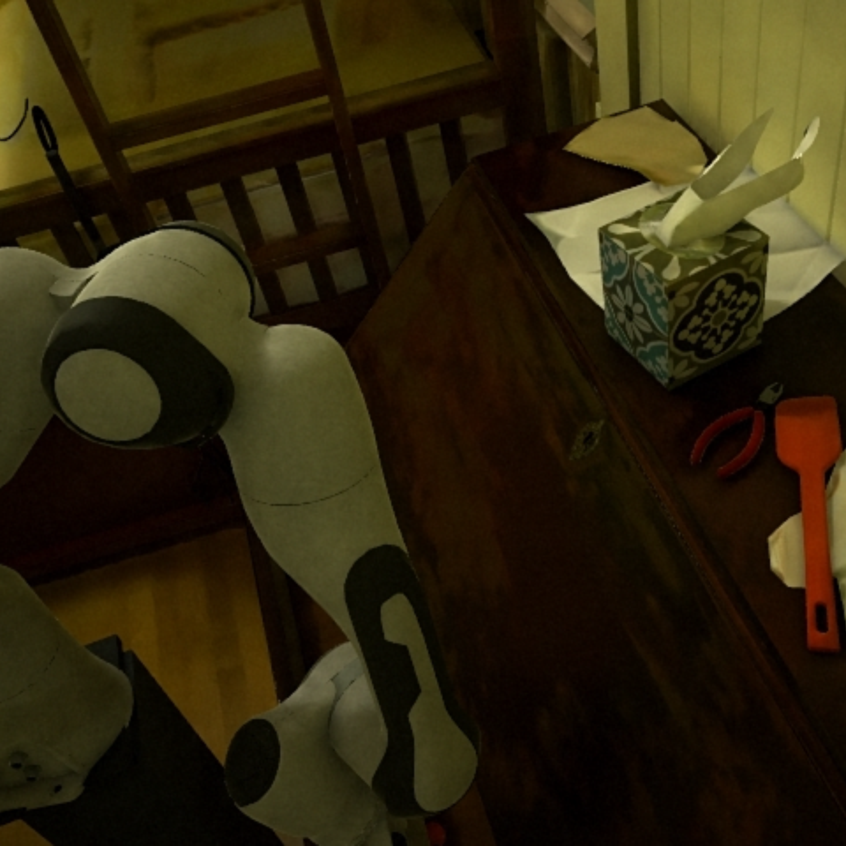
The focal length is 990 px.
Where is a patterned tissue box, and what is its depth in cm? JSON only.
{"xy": [670, 330], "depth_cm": 89.3}
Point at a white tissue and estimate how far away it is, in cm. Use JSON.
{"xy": [700, 210], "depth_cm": 87.3}
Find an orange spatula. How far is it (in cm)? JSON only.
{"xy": [811, 452], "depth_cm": 86.4}
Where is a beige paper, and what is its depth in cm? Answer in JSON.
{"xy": [631, 141], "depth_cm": 124.9}
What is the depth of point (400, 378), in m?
1.27
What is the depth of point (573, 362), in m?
1.01
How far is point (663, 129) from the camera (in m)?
1.26
